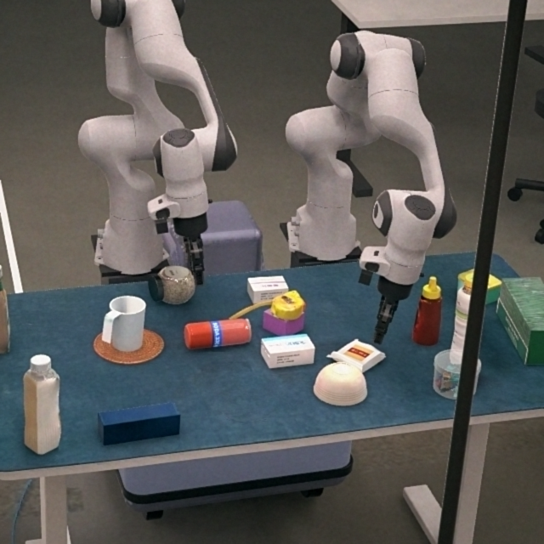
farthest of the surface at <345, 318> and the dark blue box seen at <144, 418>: the surface at <345, 318>
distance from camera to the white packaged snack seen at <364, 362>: 326 cm
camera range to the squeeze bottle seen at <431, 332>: 337 cm
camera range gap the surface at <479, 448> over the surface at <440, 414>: 48 cm
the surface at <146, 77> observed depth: 344 cm
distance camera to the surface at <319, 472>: 387 cm
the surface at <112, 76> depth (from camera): 344 cm
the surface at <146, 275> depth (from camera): 361 cm
